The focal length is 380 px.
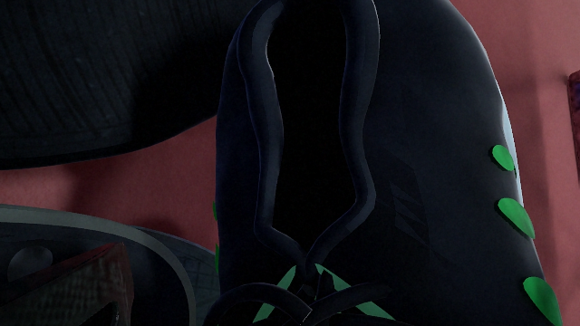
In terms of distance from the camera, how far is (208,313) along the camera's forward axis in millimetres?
82

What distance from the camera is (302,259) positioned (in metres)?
0.071

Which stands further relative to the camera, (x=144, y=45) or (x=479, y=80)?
(x=144, y=45)

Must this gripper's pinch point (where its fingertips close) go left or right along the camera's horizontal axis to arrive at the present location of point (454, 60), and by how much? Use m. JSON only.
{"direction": "right", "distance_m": 0.024}

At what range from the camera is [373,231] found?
0.066 m

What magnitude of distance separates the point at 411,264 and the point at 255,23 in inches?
2.74

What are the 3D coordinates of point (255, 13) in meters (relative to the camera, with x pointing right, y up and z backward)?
(-0.009, 0.039, -0.098)

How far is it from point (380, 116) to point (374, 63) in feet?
0.044

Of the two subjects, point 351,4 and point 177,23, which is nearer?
point 351,4

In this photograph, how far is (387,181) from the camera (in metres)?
0.071

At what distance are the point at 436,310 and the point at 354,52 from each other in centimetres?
5.6

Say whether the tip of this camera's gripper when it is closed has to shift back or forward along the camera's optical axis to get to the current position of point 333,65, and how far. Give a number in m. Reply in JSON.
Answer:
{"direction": "forward", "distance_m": 0.046}

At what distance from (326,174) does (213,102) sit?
6.0 cm

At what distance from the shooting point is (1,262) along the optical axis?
0.079m

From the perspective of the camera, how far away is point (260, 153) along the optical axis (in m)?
0.089

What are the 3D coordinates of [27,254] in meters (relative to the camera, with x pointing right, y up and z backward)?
(-0.057, -0.020, -0.082)

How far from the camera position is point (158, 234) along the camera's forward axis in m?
0.178

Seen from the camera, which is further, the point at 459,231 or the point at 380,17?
the point at 380,17

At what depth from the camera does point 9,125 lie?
0.118 metres

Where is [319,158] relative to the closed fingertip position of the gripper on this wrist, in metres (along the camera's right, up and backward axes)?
(-0.004, 0.024, -0.051)

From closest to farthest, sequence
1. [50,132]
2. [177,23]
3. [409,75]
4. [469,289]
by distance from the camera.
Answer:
[469,289] → [409,75] → [50,132] → [177,23]

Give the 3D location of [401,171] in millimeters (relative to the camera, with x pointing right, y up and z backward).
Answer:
(21, -2, -72)

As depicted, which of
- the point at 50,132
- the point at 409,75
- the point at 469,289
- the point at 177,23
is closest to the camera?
the point at 469,289

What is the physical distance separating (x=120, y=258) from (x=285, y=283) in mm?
34

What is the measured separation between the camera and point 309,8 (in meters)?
0.099

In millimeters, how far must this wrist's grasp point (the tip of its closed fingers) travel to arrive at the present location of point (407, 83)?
42
